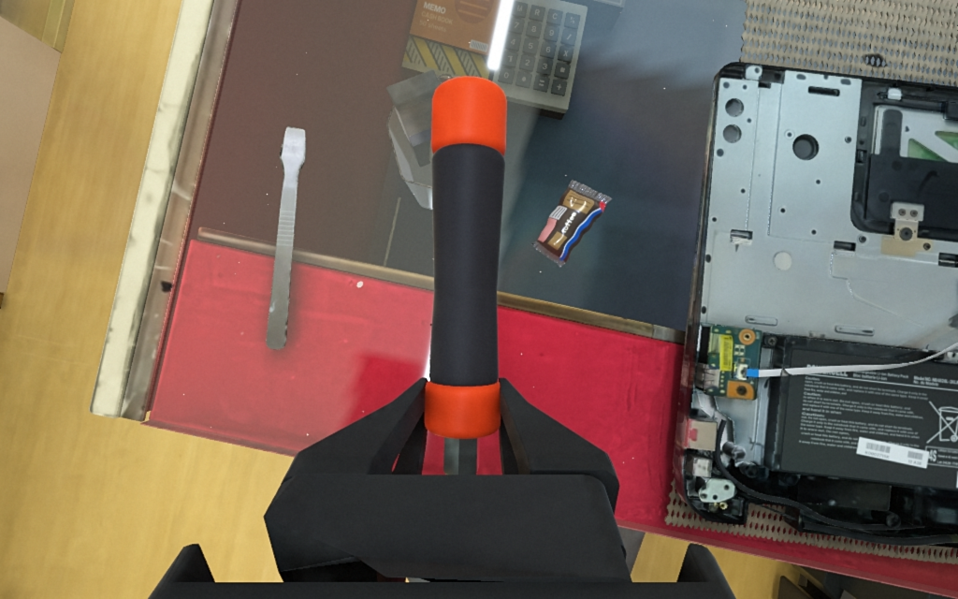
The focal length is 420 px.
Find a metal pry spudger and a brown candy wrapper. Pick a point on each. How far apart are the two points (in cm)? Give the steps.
Metal pry spudger: at (280, 285), depth ~ 22.8 cm
Brown candy wrapper: at (571, 217), depth ~ 22.1 cm
Offset across the image ~ 16.1 cm
Depth offset = 22.8 - 22.1 = 0.7 cm
Straight-line distance = sqrt(offset across the image**2 + depth offset**2) = sqrt(16.1**2 + 0.7**2) = 16.1 cm
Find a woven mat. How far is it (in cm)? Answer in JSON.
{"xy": [921, 64], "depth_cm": 23.3}
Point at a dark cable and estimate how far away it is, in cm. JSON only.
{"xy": [718, 443], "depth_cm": 21.9}
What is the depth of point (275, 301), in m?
0.228
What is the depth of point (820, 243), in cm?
22.4
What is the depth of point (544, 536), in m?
0.078
